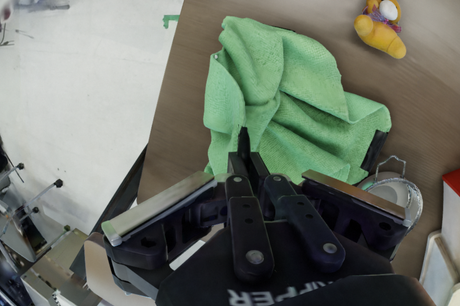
**Question:** how far r the fingers from the orange plush toy at [381, 37]
(Unit: inches)
**Answer:** 6.8 inches, roughly.

